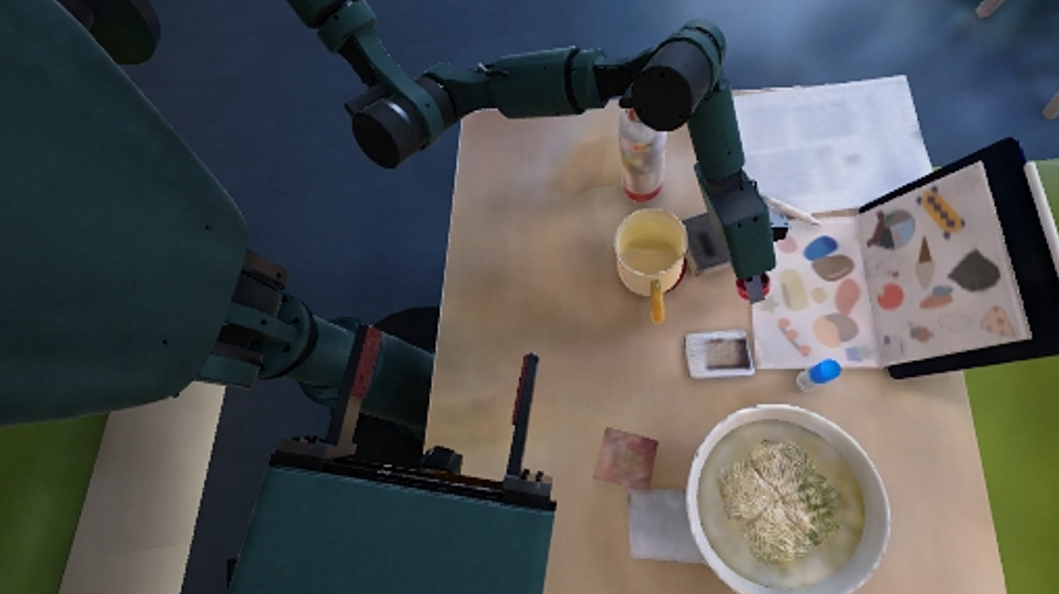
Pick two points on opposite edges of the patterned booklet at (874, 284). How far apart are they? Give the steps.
Physical size ≈ 21.8 cm
Edges: (855, 216), (897, 364)
Apparent size = √((897 - 855)² + (364 - 216)²) = 154 px
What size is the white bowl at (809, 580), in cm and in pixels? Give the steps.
Physical size ≈ 21.0 cm
Edges: (717, 577), (854, 439)
Apparent size = √((854 - 717)² + (577 - 439)²) = 194 px
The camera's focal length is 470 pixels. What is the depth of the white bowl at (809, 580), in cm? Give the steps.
Depth = focal length × physical size / apparent size = 470 × 21.0 / 194 = 50.9 cm
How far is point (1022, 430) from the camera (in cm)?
82.9
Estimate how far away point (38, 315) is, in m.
0.327
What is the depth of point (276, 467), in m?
0.239
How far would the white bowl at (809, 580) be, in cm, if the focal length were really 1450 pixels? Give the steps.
Depth = focal length × physical size / apparent size = 1450 × 21.0 / 194 = 157.0 cm
